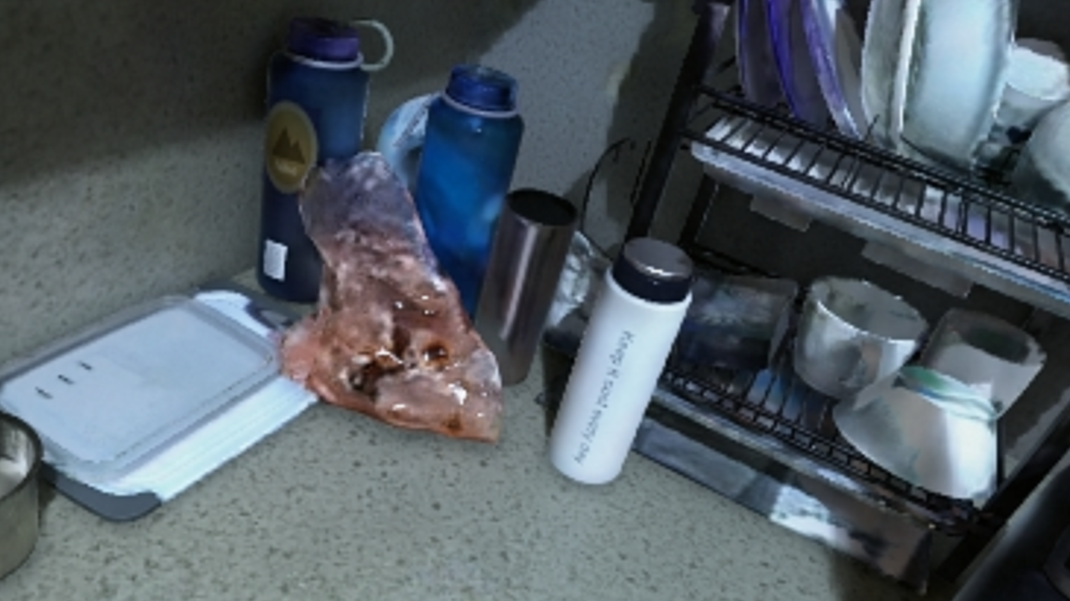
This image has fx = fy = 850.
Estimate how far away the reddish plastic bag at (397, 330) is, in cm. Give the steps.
Actual span ≈ 22.4 cm
Edges: (388, 425), (410, 196)
Apparent span = √((410 - 388)² + (425 - 196)²) = 230 px
Distance from the camera = focal length · actual span / apparent span = 850 · 22.4 / 230 = 82.8 cm
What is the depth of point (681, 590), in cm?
69.8
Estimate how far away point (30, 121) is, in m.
0.641
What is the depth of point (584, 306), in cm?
89.3
